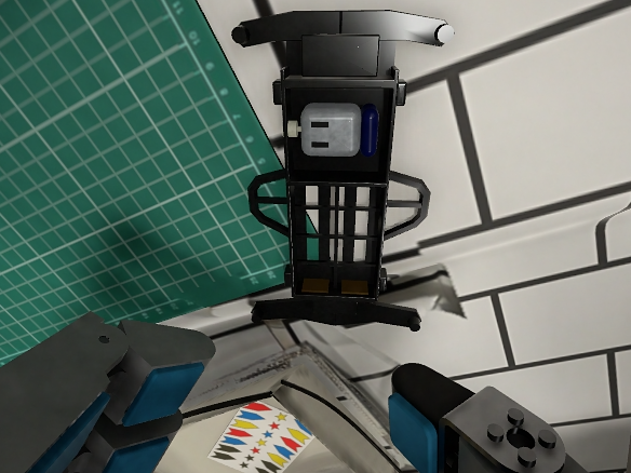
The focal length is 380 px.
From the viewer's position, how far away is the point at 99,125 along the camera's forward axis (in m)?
0.15

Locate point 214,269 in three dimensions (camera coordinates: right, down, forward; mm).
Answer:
(-50, 16, 186)

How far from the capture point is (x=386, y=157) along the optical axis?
5.47 inches

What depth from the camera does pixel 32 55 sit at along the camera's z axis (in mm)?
143

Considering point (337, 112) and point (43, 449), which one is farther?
point (337, 112)

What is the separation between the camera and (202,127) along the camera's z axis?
0.493 ft

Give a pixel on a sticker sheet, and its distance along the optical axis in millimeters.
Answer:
(272, 446), 316 millimeters

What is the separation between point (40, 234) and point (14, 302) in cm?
5.8

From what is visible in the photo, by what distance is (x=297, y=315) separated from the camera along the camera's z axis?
192 millimetres

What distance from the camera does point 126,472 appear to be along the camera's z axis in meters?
0.12

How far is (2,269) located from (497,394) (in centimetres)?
23.9

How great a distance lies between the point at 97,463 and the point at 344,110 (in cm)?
13.8

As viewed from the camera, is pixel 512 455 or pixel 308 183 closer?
pixel 512 455

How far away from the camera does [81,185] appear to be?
6.70 inches

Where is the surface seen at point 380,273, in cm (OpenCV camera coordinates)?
(2.9, 1.6, 16.7)

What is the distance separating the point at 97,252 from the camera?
0.19 metres

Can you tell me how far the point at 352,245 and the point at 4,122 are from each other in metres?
0.16

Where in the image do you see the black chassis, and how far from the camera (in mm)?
(340, 90), 137 mm
